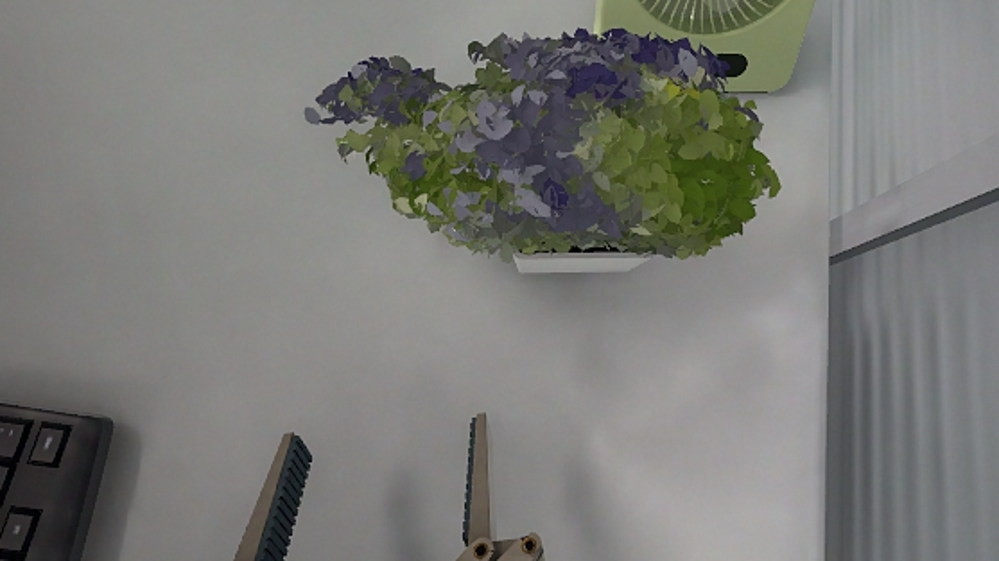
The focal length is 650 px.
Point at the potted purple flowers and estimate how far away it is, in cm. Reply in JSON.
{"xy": [662, 155], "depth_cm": 27.0}
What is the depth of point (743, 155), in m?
0.271
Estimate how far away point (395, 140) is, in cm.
32.8
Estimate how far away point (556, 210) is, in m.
0.263
